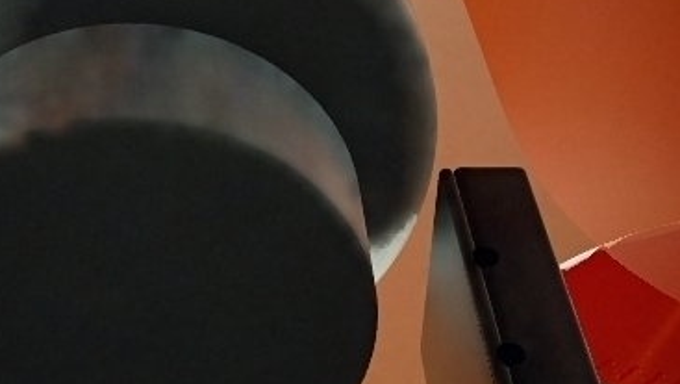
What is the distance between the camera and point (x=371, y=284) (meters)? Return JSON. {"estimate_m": 0.108}
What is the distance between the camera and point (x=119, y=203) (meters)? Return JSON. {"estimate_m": 0.102}
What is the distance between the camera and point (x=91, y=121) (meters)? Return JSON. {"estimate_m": 0.098}
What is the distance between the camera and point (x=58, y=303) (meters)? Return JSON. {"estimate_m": 0.107}
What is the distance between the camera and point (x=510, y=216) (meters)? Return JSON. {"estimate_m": 0.115}
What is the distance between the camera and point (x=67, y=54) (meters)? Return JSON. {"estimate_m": 0.106}
